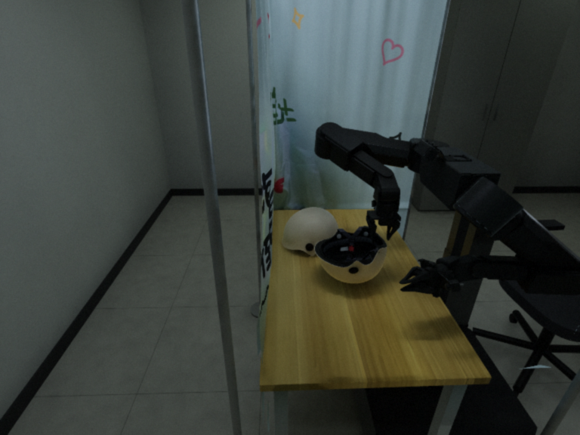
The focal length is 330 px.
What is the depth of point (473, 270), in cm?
94.4
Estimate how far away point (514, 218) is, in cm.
83.1
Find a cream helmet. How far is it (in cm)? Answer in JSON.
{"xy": [344, 265], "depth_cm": 110.3}
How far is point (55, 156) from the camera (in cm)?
178.6
